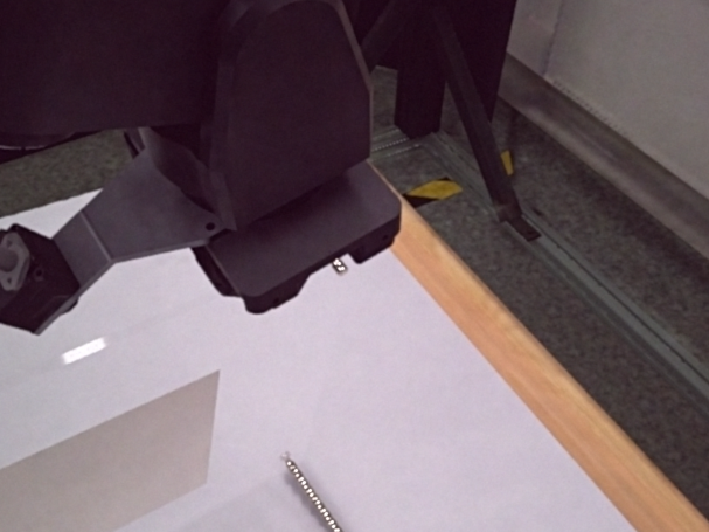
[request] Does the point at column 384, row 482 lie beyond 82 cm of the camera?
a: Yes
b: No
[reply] b
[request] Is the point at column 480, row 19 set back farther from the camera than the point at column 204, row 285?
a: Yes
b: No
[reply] a
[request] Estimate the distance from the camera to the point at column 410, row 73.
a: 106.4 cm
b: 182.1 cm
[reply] b
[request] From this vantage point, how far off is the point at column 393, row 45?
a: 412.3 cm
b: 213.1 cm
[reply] b
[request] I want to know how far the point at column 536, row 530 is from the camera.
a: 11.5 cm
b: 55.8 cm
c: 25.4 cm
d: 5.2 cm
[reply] b
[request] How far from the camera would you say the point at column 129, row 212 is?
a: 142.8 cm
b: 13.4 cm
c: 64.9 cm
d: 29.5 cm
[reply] d
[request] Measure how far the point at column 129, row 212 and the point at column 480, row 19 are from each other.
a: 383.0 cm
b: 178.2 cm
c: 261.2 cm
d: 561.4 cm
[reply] b
